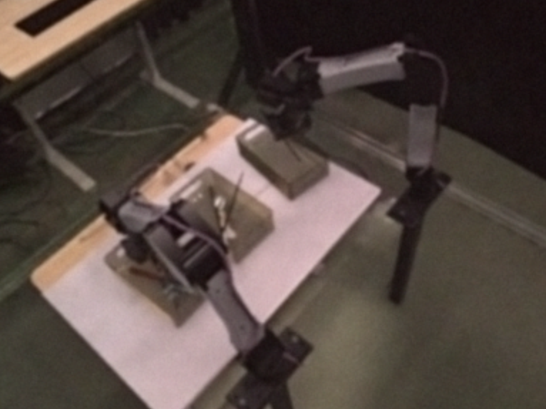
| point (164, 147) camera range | 2.39 m |
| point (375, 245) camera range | 1.92 m |
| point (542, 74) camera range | 1.78 m |
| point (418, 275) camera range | 1.82 m |
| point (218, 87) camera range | 2.62 m |
